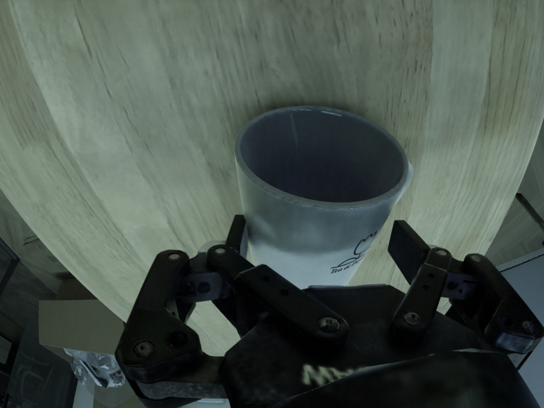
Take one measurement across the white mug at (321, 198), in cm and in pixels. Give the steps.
True span ≈ 7.8 cm
Edge pixels: (234, 144), (378, 233)
Span in pixels = √((378 − 234)² + (233 − 144)²) = 169 px
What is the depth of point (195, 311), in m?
0.324
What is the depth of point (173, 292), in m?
0.089
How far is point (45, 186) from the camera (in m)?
0.186
